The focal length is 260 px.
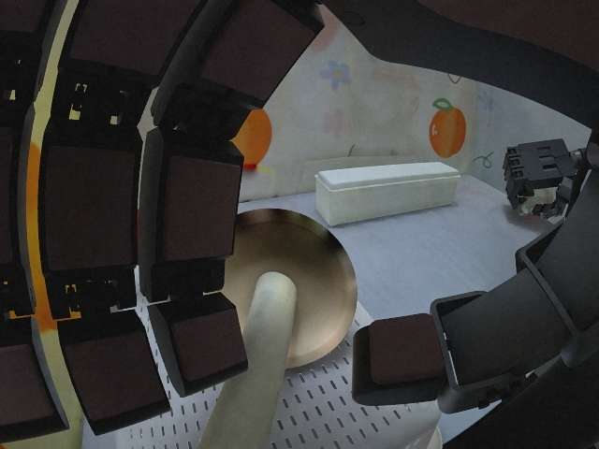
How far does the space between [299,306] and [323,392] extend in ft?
0.446

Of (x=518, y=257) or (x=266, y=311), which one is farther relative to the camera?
(x=266, y=311)

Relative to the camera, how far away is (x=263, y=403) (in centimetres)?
8.2

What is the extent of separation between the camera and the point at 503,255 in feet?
1.241

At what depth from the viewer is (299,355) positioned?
0.449 feet

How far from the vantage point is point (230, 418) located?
0.237 ft

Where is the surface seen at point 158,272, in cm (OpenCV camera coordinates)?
(-4.3, 1.5, 7.0)

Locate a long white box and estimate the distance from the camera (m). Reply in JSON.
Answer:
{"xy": [432, 179], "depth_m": 0.500}

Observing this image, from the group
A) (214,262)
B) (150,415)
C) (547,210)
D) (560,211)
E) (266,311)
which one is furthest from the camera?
(547,210)

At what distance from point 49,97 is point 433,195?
0.700 m

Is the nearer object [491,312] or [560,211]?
[491,312]

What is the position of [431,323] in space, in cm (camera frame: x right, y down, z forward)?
(4.0, 3.0, 6.7)

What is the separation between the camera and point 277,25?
52 mm

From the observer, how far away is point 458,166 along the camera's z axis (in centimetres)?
73.9

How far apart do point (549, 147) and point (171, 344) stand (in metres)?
0.712

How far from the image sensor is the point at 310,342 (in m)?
0.144

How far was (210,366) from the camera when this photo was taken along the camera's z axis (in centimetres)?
6.8
